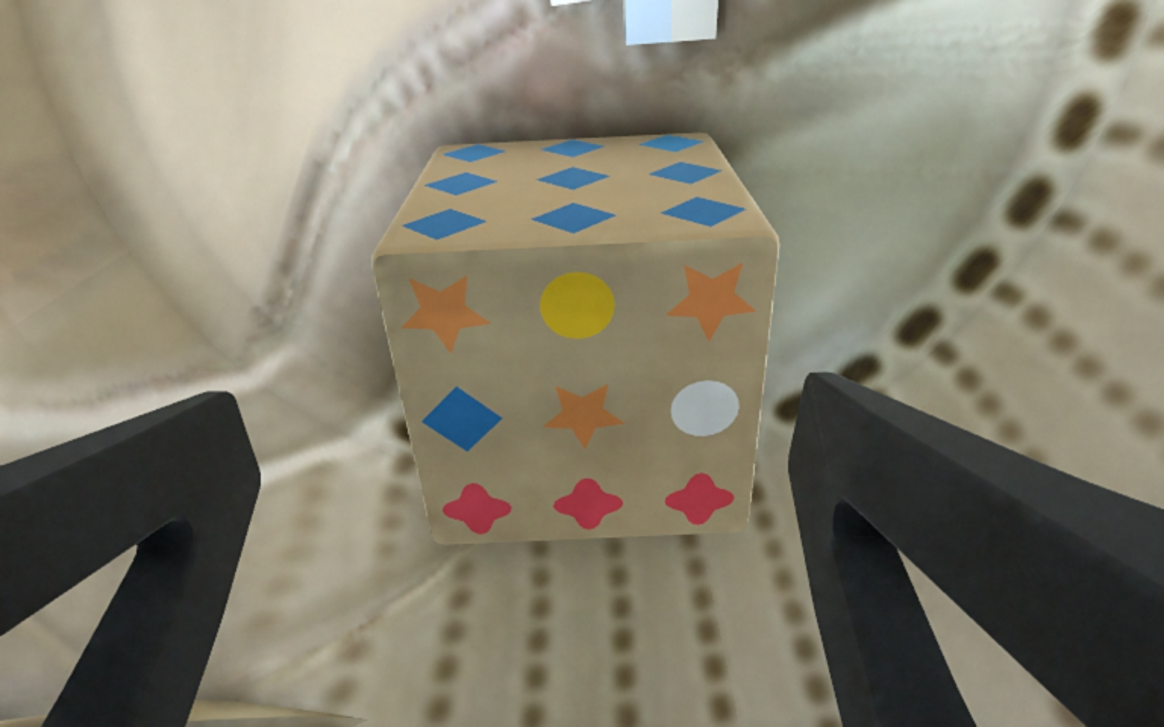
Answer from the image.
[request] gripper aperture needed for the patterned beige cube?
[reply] 5.4cm
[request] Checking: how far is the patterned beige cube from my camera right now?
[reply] 10.1cm
